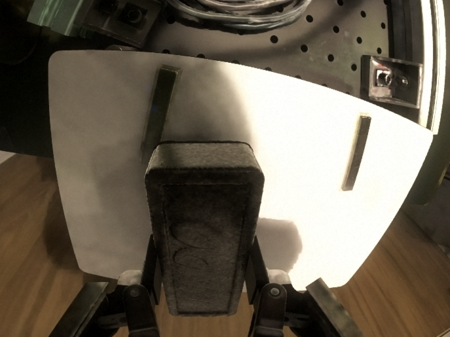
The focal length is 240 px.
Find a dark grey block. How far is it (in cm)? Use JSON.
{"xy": [199, 207], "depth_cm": 10.3}
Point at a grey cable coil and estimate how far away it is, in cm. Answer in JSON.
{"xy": [232, 21], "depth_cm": 13.6}
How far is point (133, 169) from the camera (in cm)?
14.7
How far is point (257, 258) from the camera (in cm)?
11.2
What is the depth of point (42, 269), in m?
0.33
